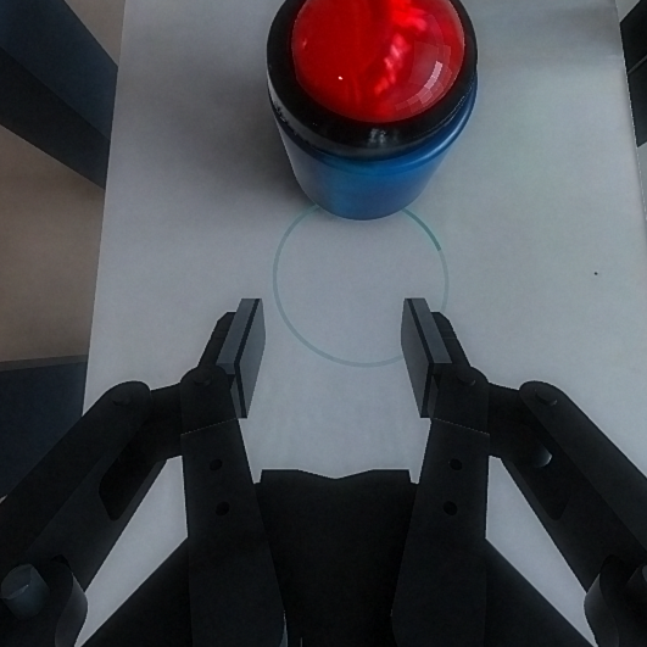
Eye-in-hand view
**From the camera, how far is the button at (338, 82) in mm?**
154 mm

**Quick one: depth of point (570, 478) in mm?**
88 mm

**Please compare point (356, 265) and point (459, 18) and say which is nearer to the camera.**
point (459, 18)

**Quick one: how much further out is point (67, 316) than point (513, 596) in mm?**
960 mm

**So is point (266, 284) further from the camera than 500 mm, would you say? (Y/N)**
N

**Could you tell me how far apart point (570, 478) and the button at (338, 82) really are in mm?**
157 mm

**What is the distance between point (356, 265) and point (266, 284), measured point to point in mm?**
64 mm

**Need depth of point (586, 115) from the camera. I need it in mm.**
264 mm

